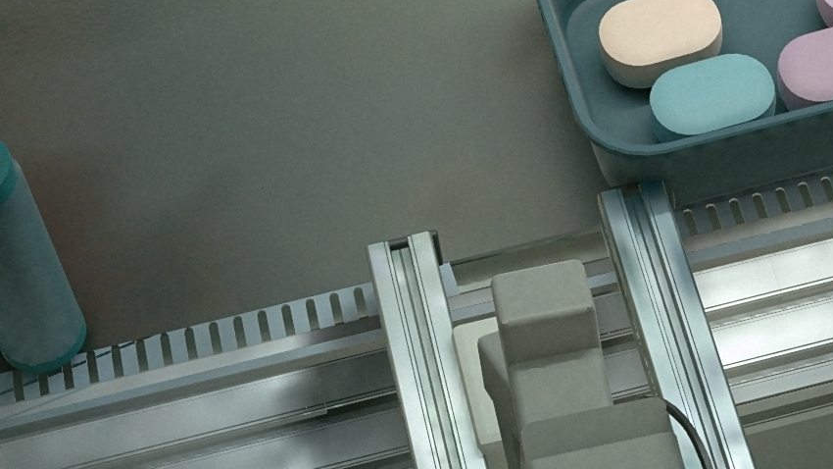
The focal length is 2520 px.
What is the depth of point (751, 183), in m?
1.152
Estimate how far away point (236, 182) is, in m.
1.176
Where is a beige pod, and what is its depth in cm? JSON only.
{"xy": [688, 32], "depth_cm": 117.9}
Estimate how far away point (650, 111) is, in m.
1.163
